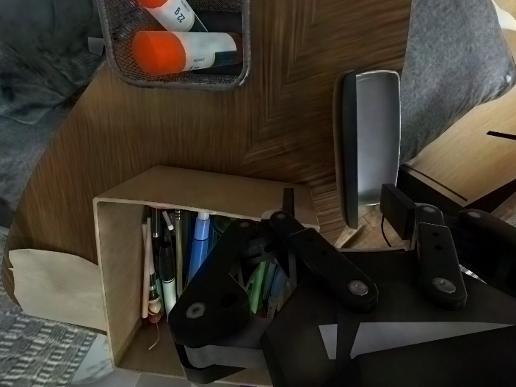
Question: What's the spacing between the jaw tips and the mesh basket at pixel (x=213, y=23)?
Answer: 8.8 inches

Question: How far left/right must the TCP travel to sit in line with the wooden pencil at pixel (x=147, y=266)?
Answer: 8.2 inches left

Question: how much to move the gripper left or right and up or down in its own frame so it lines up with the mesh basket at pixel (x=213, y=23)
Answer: 4.5 inches left and 5.5 inches up

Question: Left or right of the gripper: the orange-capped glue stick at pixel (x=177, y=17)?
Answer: left

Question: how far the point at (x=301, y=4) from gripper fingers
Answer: 8.3 inches

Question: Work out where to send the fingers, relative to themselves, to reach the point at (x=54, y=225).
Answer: 14.4 inches left, 4.2 inches down and 4.9 inches forward

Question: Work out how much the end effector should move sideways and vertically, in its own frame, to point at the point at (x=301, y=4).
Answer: 0.8 inches left and 6.2 inches up

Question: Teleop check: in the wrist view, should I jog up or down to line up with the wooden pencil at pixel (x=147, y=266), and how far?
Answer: 5.2 inches down

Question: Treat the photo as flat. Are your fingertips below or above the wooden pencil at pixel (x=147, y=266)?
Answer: above

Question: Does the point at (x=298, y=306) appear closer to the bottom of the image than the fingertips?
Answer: yes

